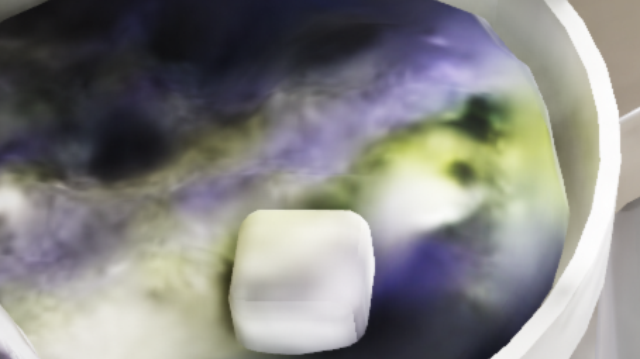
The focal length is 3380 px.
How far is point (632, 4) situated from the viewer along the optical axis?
597 millimetres

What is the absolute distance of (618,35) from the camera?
592 millimetres

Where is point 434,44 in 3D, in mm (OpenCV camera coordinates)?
(18, -21, 535)

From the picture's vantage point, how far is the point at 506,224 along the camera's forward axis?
0.510 metres

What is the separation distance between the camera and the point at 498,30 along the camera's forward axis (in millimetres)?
544

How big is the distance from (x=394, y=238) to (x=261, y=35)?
51mm

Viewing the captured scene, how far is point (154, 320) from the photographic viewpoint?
0.503m

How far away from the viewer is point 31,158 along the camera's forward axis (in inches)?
20.78

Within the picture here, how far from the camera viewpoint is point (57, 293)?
50.8cm

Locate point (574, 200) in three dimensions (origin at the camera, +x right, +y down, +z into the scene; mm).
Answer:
(40, 3, 530)

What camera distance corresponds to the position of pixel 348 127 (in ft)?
1.715

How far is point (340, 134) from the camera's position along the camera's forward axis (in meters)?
0.523

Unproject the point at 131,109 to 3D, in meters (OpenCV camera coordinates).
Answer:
(-0.030, -0.011, 0.532)

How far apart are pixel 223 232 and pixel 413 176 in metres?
0.030
